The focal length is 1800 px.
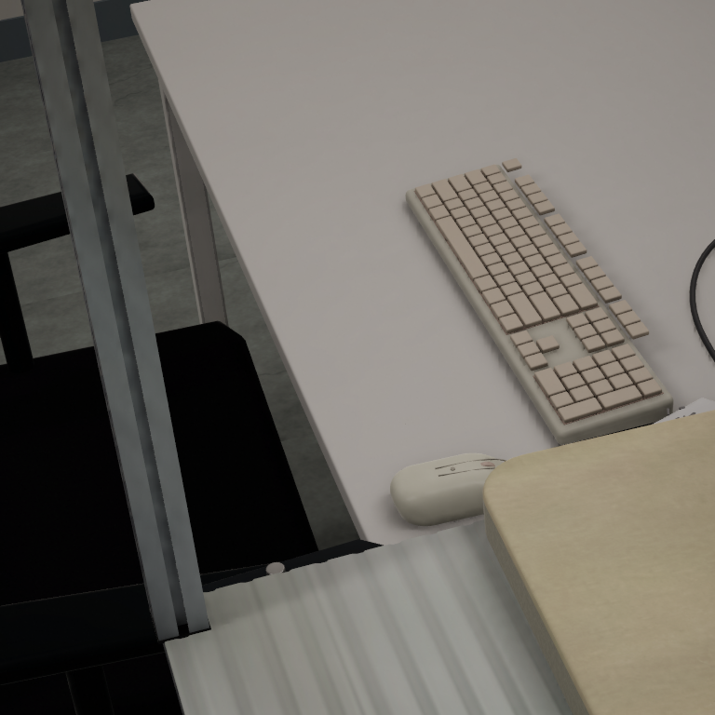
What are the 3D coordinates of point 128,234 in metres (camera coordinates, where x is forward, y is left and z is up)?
(1.142, 0.145, 0.078)

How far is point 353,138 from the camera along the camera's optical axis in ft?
7.084

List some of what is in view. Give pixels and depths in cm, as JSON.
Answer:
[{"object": "mouse", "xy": [439, 480], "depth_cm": 155.7}, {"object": "keyboard", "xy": [524, 260], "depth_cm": 185.2}]

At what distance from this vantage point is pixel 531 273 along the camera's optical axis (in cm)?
182.7

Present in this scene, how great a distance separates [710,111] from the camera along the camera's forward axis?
2131mm

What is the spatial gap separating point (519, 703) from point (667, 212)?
82.4 centimetres

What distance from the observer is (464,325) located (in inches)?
71.23

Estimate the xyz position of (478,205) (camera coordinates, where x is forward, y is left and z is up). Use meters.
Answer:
(1.950, -0.130, 0.164)

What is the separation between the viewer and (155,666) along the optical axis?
73.44 inches

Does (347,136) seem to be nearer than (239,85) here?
Yes

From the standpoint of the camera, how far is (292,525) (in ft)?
6.667

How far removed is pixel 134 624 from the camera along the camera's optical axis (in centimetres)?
160.3

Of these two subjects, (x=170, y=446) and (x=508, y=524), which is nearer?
(x=170, y=446)

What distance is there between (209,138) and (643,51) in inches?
22.09

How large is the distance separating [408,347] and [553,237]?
217 millimetres

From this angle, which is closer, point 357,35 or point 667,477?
point 667,477

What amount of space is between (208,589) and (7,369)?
3.328 ft

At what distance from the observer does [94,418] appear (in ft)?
7.334
